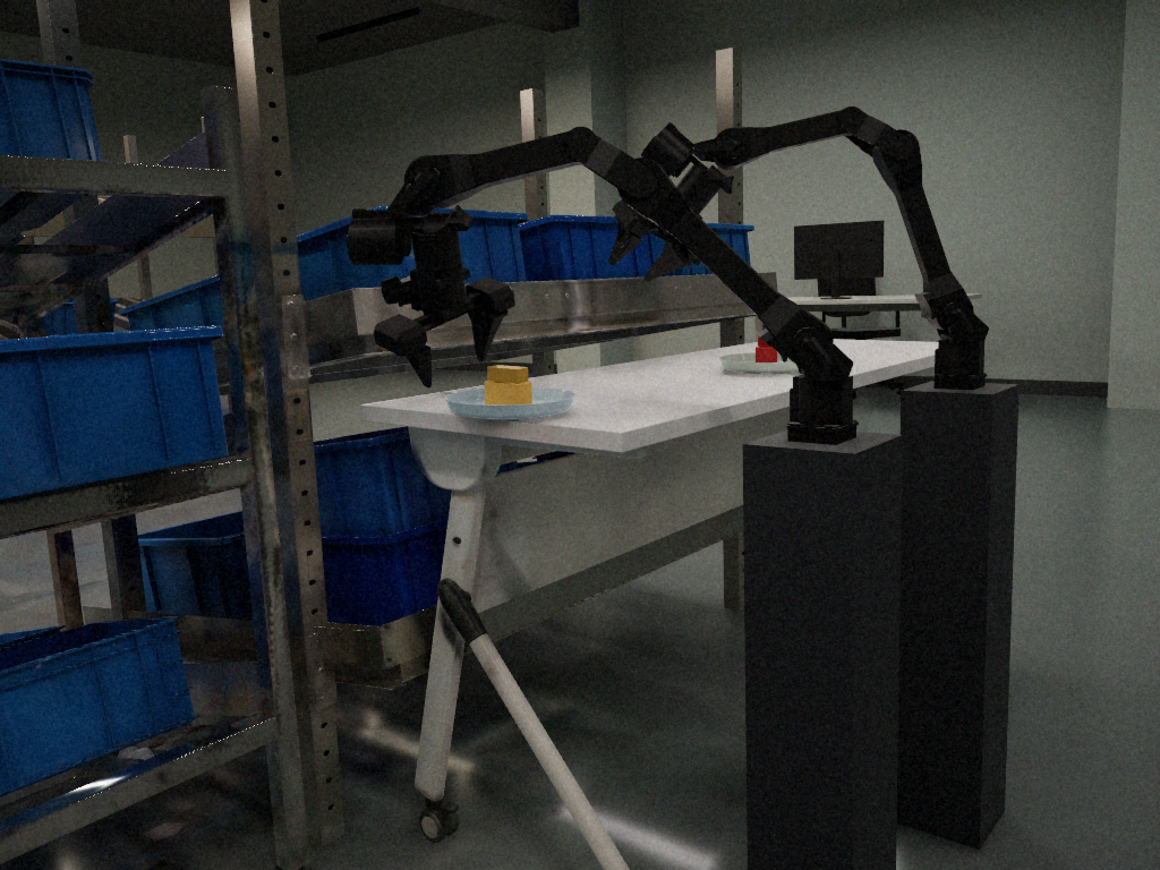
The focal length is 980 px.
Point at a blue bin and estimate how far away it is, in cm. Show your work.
Location: (60, 386)
Edge pixels: (106, 332), (116, 477)
Size in the image = sqrt((116 - 106)^2 + (477 - 332)^2) = 145 px
True size: about 17.4 cm
Depth = focal length * true size / size in the image = 980 * 17.4 / 145 = 117.6 cm
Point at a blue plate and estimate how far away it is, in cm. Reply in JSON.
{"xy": [544, 407], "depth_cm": 130.2}
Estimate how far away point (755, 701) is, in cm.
120.8
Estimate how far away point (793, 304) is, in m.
1.126
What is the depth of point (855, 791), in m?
1.149
